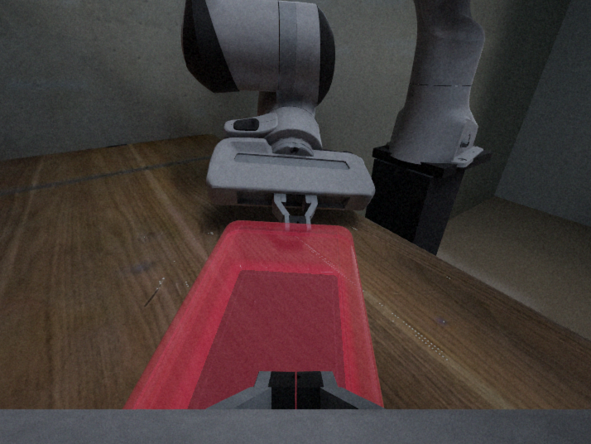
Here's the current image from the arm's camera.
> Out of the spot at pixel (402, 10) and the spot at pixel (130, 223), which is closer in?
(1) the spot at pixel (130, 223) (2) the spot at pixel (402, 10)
1
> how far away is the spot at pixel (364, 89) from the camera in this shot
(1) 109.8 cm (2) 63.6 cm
1
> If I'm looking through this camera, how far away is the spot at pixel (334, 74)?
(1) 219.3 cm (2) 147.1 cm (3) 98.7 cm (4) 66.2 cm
3
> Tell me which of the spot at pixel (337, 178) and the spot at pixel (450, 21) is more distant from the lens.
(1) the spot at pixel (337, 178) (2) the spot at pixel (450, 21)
2
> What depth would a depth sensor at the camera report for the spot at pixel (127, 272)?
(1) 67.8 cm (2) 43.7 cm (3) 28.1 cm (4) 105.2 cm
3
